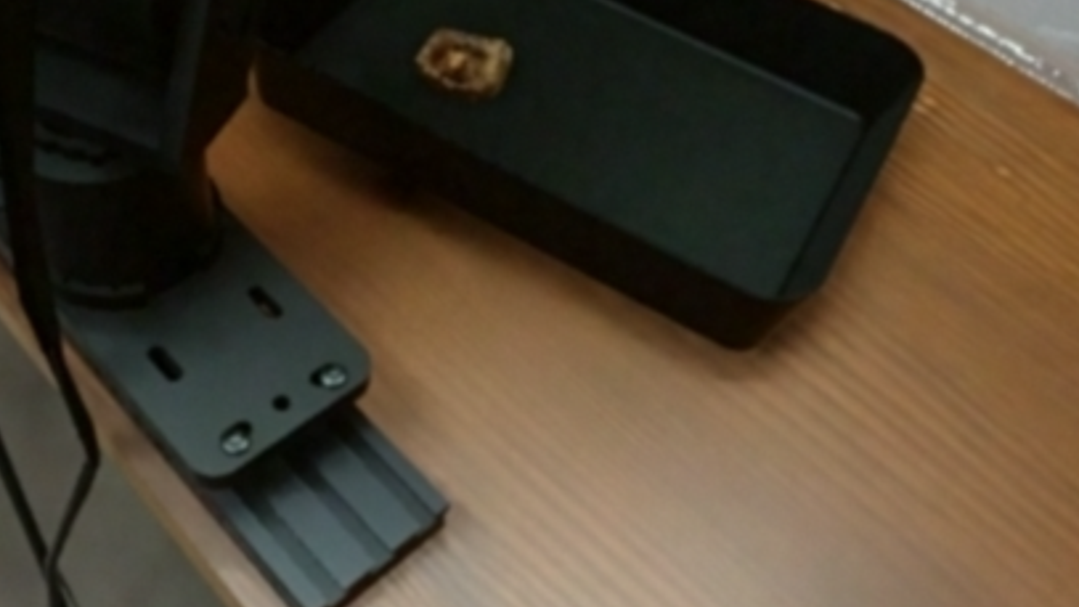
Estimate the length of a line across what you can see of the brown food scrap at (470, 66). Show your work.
Real span: about 4.2 cm
Edge pixels: (419, 56), (505, 74)
Span in the image = sqrt((505 - 419)^2 + (74 - 56)^2) = 88 px
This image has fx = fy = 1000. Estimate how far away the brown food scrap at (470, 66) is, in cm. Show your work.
Distance = focal length * real span / span in the image = 1000 * 4.2 / 88 = 47.7 cm
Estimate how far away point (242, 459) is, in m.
0.31
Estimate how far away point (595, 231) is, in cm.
39.2
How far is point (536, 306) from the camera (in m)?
0.41
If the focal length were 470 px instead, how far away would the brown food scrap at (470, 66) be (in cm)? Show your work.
Distance = focal length * real span / span in the image = 470 * 4.2 / 88 = 22.4 cm
